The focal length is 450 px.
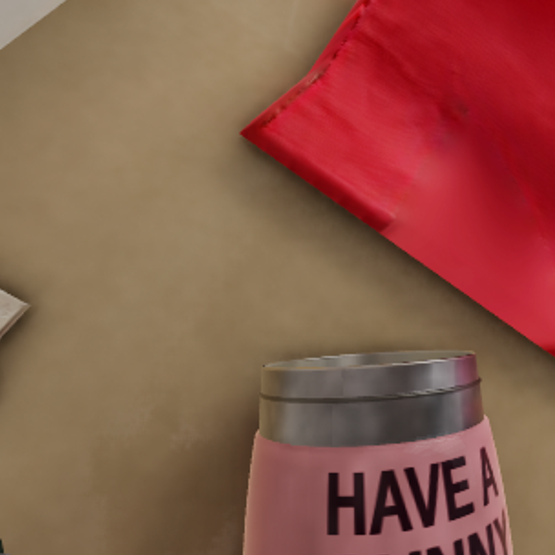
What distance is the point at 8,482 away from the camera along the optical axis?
20.1 centimetres

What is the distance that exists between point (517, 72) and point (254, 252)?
6.65 inches

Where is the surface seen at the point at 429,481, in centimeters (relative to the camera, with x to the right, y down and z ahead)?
(4.2, 5.1, 13.0)

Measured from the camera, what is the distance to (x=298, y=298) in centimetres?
21.6

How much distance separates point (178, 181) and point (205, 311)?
2.37 inches

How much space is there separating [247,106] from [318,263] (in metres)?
0.088

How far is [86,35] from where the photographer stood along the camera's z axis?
221 millimetres

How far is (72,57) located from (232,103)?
76 millimetres

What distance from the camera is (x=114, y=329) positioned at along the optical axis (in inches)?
8.21

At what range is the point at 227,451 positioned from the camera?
0.207m

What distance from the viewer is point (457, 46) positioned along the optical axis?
20.6cm

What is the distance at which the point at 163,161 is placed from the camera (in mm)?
218

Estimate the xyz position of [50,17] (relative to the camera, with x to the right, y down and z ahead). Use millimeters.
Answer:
(-110, -129, 221)

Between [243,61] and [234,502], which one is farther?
[243,61]

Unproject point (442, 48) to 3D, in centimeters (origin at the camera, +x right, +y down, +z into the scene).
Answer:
(8.7, -12.3, 20.6)

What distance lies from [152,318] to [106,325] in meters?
0.016

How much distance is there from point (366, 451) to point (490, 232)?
0.125m

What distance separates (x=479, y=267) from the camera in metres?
0.204

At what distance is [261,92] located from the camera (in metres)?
0.226
